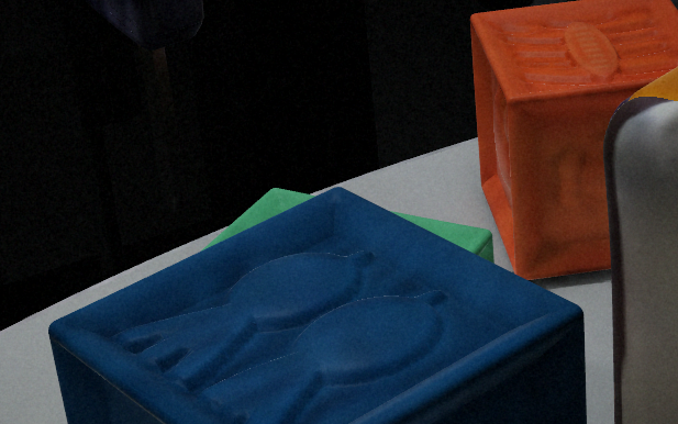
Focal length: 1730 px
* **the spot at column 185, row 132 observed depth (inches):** 88
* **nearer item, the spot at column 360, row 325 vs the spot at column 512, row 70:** spot at column 360, row 325
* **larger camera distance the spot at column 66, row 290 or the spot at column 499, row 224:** spot at column 66, row 290
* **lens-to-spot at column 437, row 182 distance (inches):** 20
